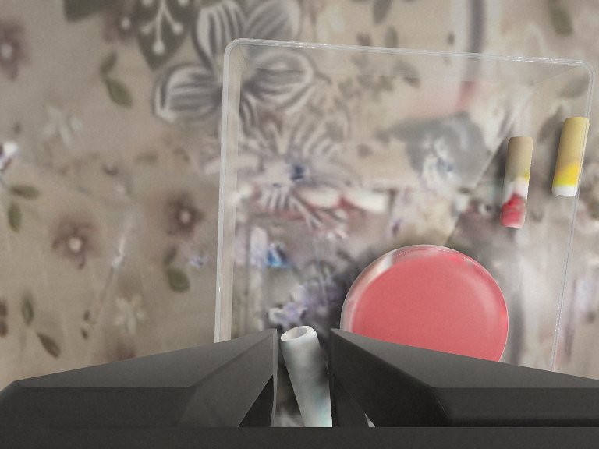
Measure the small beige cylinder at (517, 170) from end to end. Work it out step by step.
Actual size ≈ 2.4 cm
Edge pixels: (511, 226), (521, 136)
Apparent size = √((521 − 511)² + (226 − 136)²) = 91 px
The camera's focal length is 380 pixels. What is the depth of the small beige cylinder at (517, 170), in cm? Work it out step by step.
Distance = focal length × actual size ÷ apparent size = 380 × 2.4 ÷ 91 = 10.0 cm
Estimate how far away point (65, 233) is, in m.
0.111
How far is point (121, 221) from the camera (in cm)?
11.1
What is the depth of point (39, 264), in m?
0.112
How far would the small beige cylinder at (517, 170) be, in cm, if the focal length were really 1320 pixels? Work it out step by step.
Distance = focal length × actual size ÷ apparent size = 1320 × 2.4 ÷ 91 = 34.8 cm
